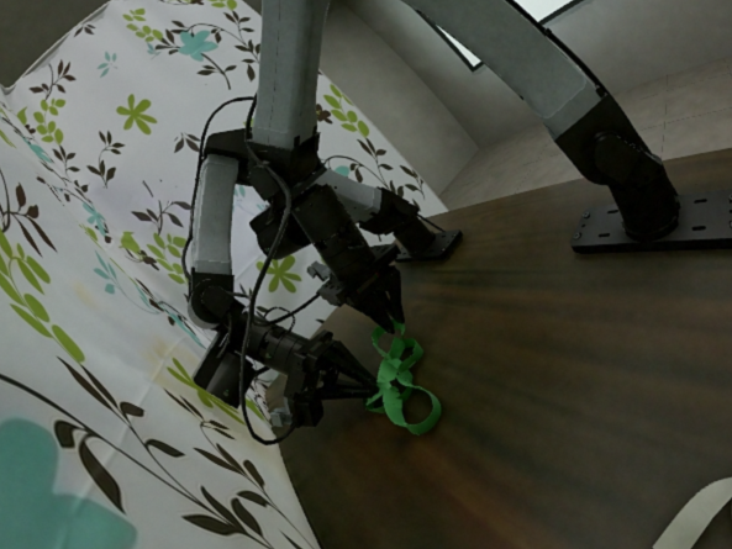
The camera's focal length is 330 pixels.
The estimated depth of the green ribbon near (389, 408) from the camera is 33.7 cm.
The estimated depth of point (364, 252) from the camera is 38.4 cm.
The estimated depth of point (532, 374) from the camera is 26.0 cm.
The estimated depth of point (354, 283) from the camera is 37.2 cm.
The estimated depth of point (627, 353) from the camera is 19.4 cm.
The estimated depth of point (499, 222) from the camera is 52.0 cm.
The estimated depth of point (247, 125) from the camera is 31.5 cm.
